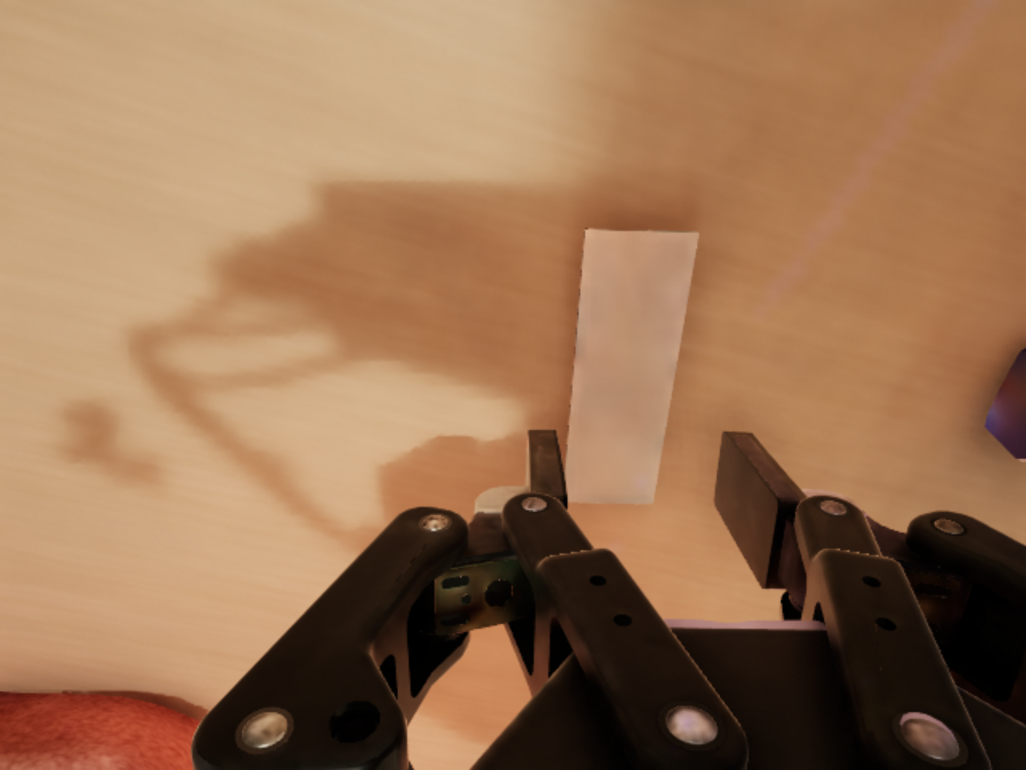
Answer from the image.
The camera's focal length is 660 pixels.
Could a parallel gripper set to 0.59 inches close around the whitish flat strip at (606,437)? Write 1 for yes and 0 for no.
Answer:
0
